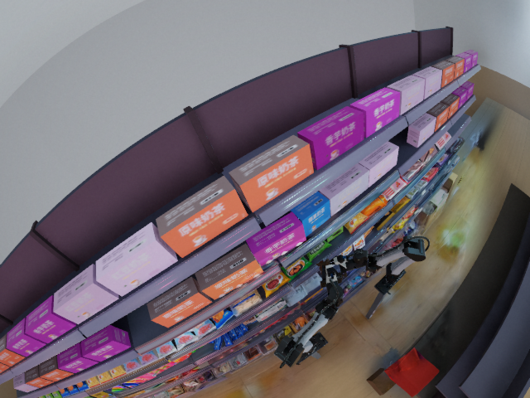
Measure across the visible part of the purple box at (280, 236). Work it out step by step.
Physical size: about 25.4 cm
Edges: (252, 253), (303, 224)
Apparent size = sqrt((303 - 252)^2 + (253 - 224)^2) = 59 px
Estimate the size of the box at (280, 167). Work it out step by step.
Physical size: about 29.4 cm
Edges: (238, 193), (310, 150)
Apparent size = sqrt((310 - 238)^2 + (193 - 150)^2) = 84 px
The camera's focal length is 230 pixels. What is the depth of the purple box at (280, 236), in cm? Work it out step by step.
Depth = focal length * physical size / apparent size = 230 * 25.4 / 59 = 99.0 cm
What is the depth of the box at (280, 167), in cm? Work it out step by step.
Depth = focal length * physical size / apparent size = 230 * 29.4 / 84 = 80.5 cm
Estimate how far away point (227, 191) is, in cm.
71.3
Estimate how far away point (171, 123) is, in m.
0.803
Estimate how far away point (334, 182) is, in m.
1.111
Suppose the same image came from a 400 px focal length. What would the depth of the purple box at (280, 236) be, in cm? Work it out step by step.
Depth = focal length * physical size / apparent size = 400 * 25.4 / 59 = 172.2 cm
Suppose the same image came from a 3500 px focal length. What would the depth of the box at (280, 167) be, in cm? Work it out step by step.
Depth = focal length * physical size / apparent size = 3500 * 29.4 / 84 = 1225.0 cm
